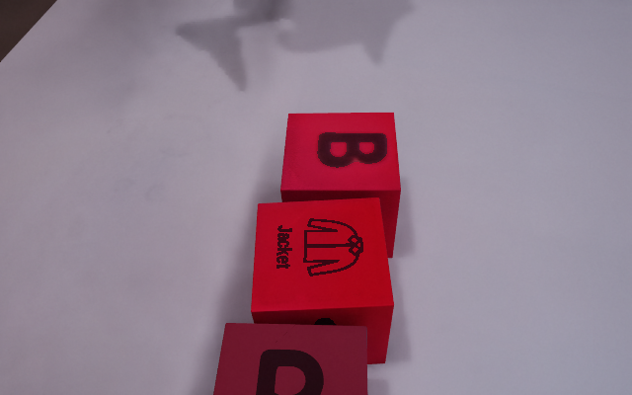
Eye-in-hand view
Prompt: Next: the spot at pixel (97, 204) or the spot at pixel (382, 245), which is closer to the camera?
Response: spot at pixel (382, 245)

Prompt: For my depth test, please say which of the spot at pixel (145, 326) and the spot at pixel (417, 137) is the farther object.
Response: spot at pixel (417, 137)

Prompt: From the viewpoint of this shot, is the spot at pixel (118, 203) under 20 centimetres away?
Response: Nope

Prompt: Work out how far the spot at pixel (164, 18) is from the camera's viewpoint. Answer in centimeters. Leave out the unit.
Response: 41.3

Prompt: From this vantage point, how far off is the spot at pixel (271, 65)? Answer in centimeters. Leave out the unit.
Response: 36.6

